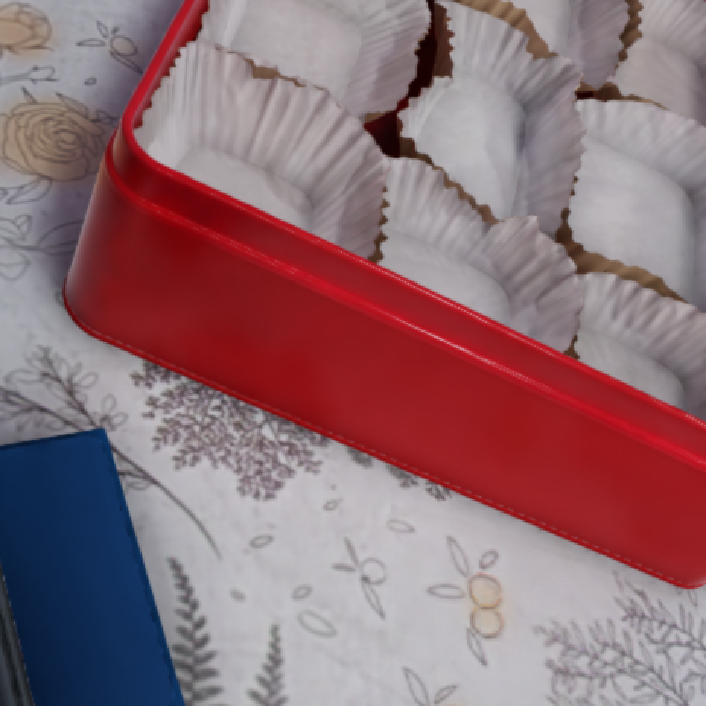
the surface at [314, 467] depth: 25.1 cm
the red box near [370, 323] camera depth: 21.5 cm
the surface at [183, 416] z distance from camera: 24.3 cm
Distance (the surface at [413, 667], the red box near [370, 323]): 8.5 cm
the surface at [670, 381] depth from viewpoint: 31.5 cm
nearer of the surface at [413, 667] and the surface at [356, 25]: the surface at [413, 667]
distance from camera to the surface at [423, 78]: 33.9 cm
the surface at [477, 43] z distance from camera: 34.5 cm
